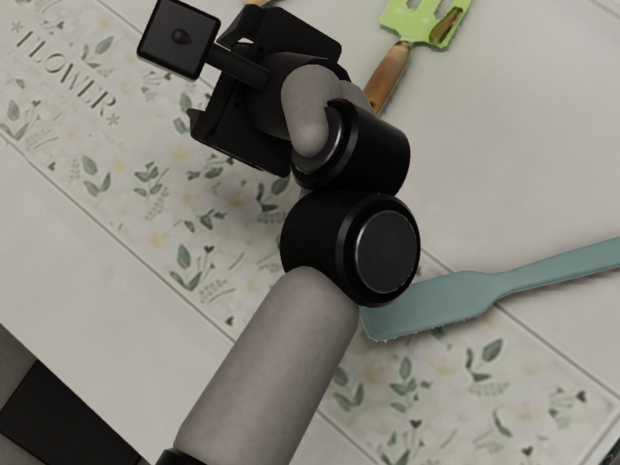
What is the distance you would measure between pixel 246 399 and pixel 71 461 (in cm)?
85.7

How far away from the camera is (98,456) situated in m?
1.314

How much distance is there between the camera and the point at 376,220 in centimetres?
56.0

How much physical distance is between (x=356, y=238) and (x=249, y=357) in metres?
0.086

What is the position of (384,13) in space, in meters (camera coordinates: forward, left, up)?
(0.892, -0.064, 0.189)

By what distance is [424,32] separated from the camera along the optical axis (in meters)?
0.881

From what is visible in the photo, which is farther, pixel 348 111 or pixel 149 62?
pixel 149 62

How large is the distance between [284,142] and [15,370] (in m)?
0.807

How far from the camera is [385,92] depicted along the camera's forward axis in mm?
852

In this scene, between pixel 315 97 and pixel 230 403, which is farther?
pixel 315 97

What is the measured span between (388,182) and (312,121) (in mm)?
58

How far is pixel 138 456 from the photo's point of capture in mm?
1310

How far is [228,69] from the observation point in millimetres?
649

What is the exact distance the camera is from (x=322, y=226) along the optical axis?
56.5cm

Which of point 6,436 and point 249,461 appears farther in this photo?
point 6,436

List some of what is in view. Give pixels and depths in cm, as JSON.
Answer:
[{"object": "grey blue scrubbing brush", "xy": [450, 297], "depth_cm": 77.8}, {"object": "green hand fork", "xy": [412, 29], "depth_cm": 88.3}]

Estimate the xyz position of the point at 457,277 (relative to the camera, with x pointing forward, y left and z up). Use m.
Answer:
(0.785, -0.112, -0.034)

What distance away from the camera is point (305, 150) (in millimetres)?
593
